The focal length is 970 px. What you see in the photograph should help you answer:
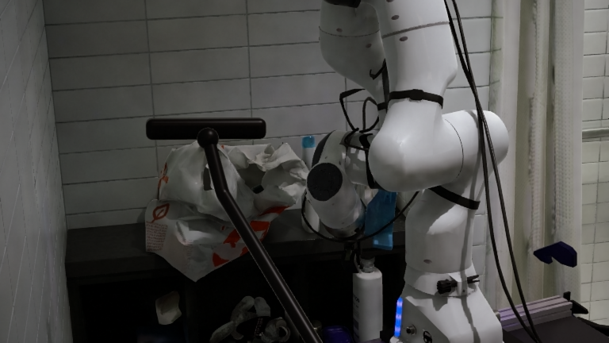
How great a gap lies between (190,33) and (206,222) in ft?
1.47

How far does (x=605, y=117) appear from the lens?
3.24m

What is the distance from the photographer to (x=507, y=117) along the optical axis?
83.17 inches

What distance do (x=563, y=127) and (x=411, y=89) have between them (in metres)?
0.74

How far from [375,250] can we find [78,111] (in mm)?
747

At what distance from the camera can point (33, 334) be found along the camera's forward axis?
4.264 feet

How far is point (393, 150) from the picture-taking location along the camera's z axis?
1.47 m

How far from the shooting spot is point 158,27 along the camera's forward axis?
217.5 centimetres

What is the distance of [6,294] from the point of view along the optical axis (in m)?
1.05

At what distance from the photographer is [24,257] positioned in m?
1.26

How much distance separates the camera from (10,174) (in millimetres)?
1190

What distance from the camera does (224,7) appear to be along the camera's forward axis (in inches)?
86.17

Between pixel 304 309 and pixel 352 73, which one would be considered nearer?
pixel 352 73

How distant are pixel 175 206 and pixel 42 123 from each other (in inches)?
14.78

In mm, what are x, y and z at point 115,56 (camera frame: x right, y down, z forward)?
(-426, -258, 2176)

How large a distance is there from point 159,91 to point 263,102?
0.24m

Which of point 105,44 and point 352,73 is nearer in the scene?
point 352,73

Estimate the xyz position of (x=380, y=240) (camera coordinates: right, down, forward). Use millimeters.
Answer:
(147, 134, 1872)

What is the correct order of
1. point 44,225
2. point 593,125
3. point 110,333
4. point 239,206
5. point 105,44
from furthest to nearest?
point 593,125
point 110,333
point 105,44
point 239,206
point 44,225

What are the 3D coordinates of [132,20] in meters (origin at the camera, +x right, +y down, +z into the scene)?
(-0.384, -0.337, 2.161)

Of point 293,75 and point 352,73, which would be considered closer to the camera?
point 352,73

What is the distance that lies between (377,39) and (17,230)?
774 mm

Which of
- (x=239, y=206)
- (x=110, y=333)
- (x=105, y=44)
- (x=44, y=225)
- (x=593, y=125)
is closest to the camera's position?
(x=44, y=225)
